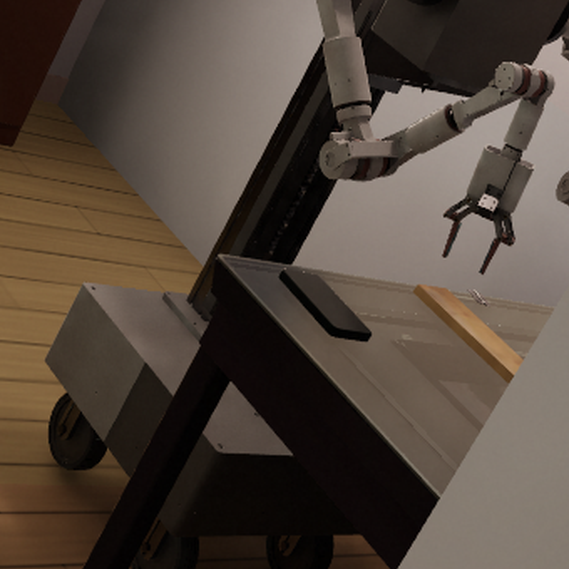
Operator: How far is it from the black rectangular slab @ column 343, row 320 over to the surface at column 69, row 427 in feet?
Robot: 3.4 ft
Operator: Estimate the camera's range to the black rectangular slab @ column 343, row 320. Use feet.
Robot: 8.0 ft
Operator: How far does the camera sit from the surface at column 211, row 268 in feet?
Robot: 10.9 ft
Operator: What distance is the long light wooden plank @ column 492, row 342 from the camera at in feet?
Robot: 8.8 ft
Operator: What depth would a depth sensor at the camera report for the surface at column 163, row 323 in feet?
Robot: 10.6 ft
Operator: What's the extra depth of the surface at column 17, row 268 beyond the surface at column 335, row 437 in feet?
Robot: 6.1 ft
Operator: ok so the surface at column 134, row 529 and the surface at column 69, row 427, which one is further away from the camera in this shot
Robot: the surface at column 69, row 427
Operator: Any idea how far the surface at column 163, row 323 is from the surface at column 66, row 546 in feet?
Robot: 1.6 ft
